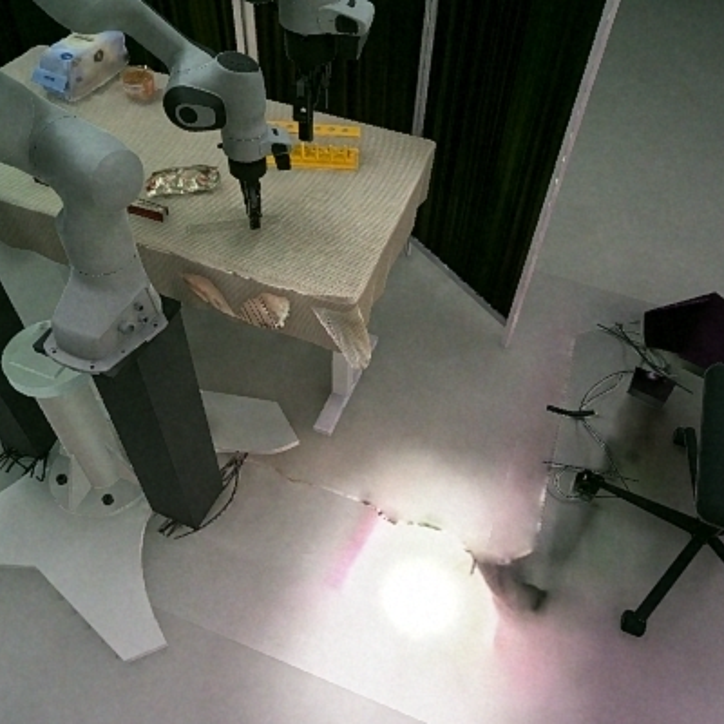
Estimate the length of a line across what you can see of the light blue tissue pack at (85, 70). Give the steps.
Actual size: about 14.5 cm
Opposite edges: (65, 38), (96, 88)
Size in the image = sqrt((96 - 65)^2 + (88 - 38)^2) = 59 px
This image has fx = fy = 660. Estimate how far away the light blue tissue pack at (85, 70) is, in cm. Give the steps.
Distance = focal length * actual size / size in the image = 660 * 14.5 / 59 = 162.2 cm
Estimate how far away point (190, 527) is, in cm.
175.1
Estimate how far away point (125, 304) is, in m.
1.131
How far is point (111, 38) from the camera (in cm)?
172.5
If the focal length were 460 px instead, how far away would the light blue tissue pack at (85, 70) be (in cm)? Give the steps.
Distance = focal length * actual size / size in the image = 460 * 14.5 / 59 = 113.1 cm
